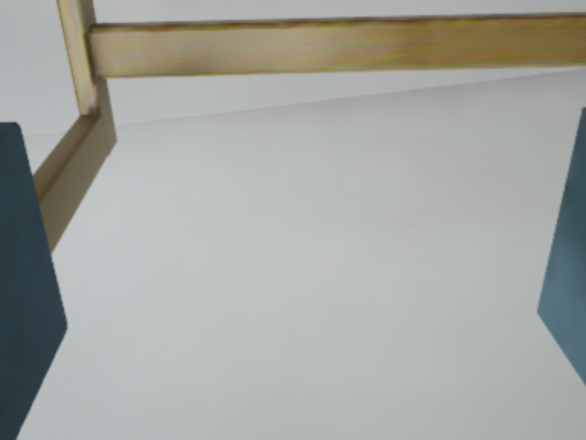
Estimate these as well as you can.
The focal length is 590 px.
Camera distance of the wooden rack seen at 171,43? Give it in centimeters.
About 23.2 centimeters
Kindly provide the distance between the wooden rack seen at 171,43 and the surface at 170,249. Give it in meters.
About 0.345 meters
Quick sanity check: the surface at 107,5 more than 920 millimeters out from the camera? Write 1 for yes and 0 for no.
0
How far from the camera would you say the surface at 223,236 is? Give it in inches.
About 21.6 inches
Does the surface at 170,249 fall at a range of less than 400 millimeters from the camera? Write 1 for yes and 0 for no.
0
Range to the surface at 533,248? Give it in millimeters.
About 494 millimeters
